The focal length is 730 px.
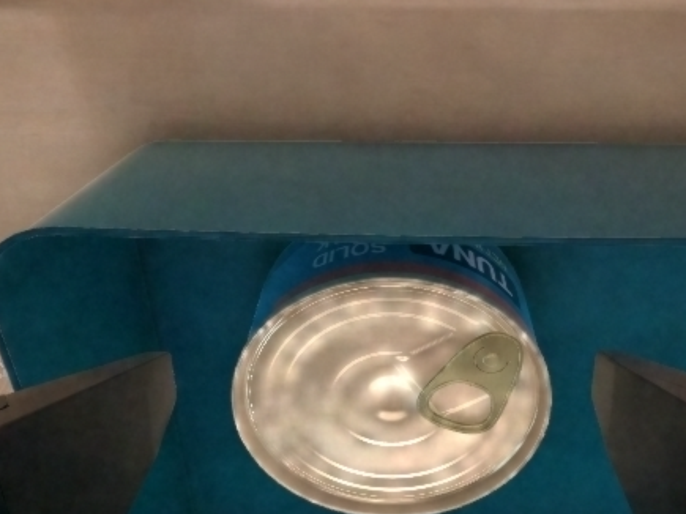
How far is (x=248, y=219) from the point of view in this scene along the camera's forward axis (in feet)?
0.51

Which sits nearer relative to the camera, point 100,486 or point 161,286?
point 100,486

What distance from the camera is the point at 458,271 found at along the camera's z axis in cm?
18.4

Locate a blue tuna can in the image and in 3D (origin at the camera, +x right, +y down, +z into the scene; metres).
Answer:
(407, 380), at (0.018, 0.034, 0.196)

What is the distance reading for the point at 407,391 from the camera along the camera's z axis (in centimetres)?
20.0

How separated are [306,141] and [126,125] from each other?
51 mm

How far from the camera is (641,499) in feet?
0.36

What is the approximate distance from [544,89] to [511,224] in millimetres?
63

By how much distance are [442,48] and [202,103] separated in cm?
6.7

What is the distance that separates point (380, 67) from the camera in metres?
0.20

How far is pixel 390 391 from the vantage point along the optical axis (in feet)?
0.66

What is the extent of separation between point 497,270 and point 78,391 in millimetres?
124

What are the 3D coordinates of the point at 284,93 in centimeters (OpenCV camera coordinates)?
(-1.6, -4.4, 20.3)

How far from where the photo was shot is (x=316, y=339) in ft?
0.62

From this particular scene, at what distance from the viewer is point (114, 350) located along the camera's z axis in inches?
8.54

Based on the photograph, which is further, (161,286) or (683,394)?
(161,286)

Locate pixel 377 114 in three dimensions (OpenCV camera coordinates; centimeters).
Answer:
(1.0, -3.9, 20.3)

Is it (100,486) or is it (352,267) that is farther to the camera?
(352,267)
